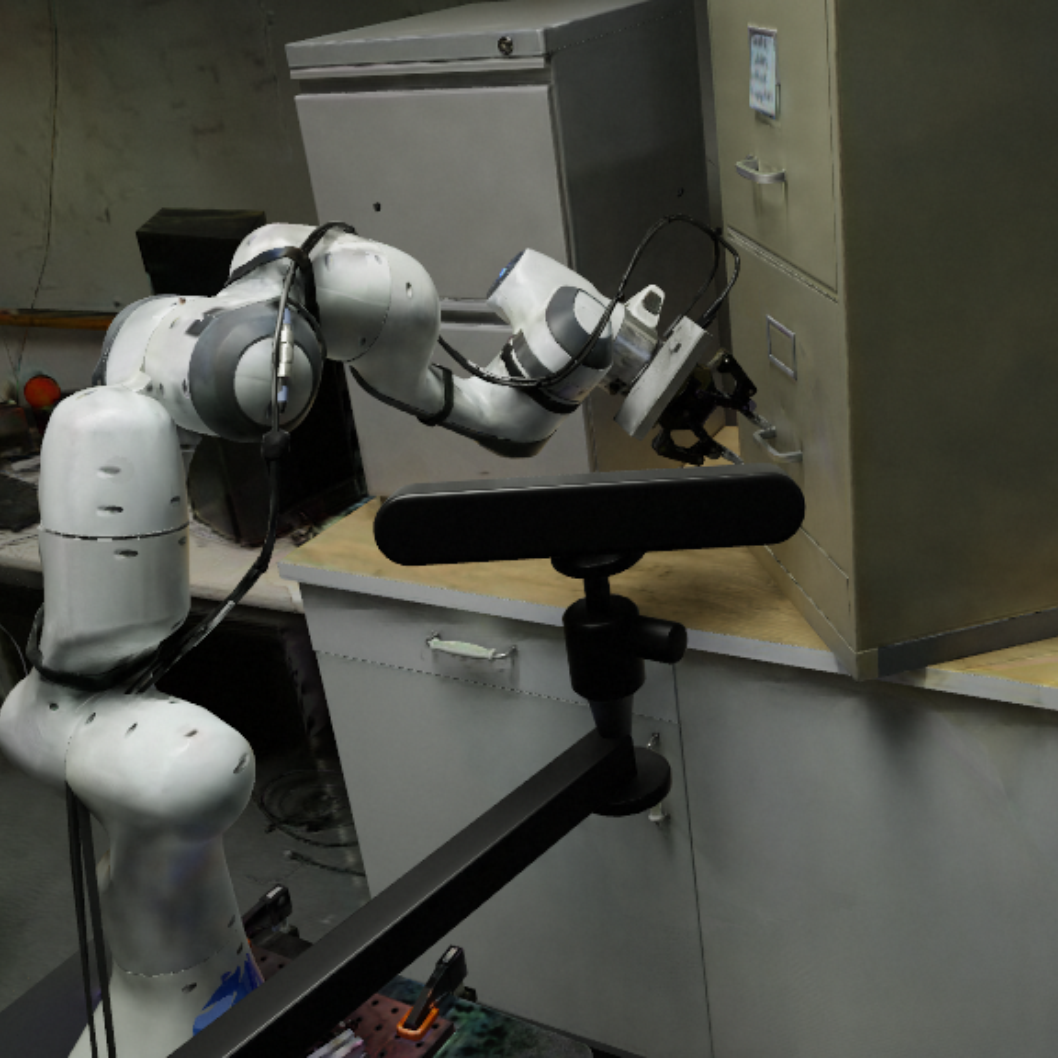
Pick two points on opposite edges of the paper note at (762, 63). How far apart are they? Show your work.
Physical size ≈ 7.7 cm
Endpoints: (762, 35), (762, 113)
Apparent size = 113 - 35 = 78 px
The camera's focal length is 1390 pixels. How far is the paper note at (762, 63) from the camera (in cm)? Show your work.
Depth = focal length · physical size / apparent size = 1390 · 7.7 / 78 = 137.2 cm
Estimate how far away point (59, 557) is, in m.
1.063
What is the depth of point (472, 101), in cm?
171.4
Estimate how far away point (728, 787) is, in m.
1.799
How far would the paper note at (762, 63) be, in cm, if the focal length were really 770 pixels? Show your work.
Depth = focal length · physical size / apparent size = 770 · 7.7 / 78 = 76.0 cm
